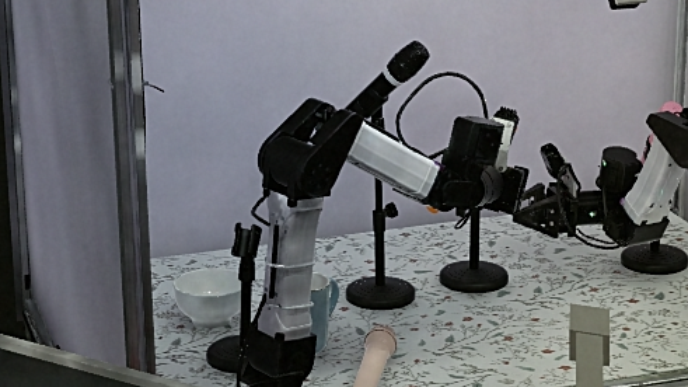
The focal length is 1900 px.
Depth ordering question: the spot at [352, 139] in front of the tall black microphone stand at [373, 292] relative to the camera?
yes
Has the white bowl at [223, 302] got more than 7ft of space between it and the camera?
yes
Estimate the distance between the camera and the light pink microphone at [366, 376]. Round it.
around 9ft
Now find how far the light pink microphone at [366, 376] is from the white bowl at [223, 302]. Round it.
around 1ft
